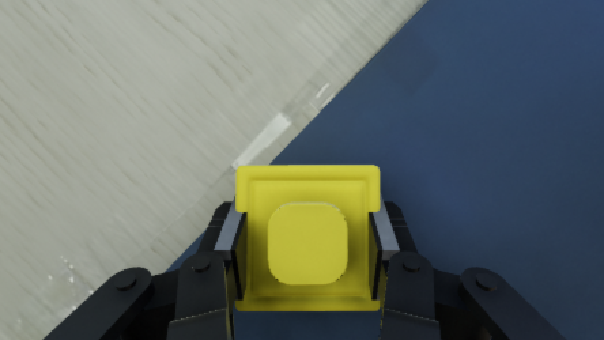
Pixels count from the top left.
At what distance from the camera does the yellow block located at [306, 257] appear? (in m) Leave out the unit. 0.107
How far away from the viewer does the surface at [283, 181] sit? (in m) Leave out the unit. 0.118
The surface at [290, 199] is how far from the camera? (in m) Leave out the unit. 0.117
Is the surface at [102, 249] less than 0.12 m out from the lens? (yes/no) no
